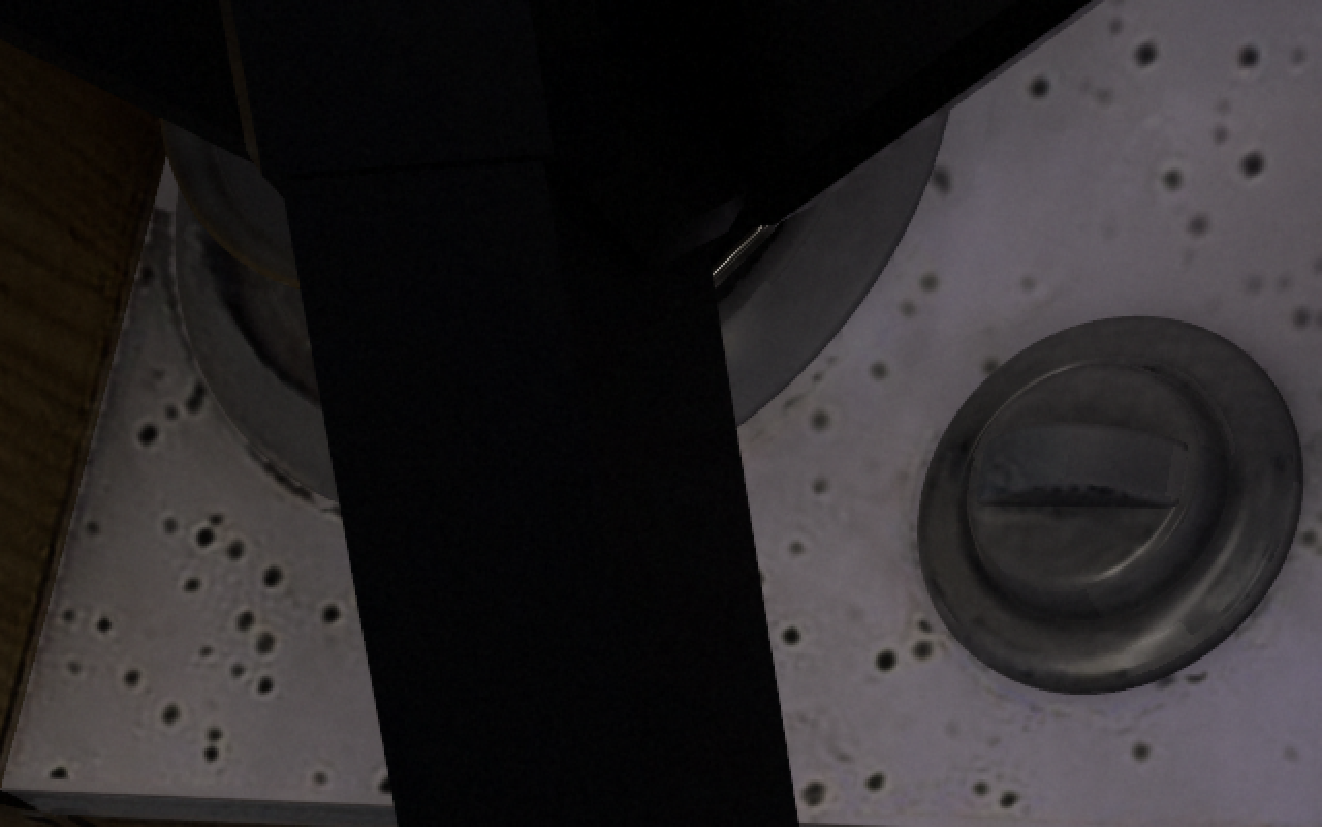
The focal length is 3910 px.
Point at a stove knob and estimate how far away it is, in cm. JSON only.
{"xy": [1141, 464], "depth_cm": 52.1}
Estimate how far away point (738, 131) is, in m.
0.262
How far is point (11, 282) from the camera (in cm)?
61.0
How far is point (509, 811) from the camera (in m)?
0.262
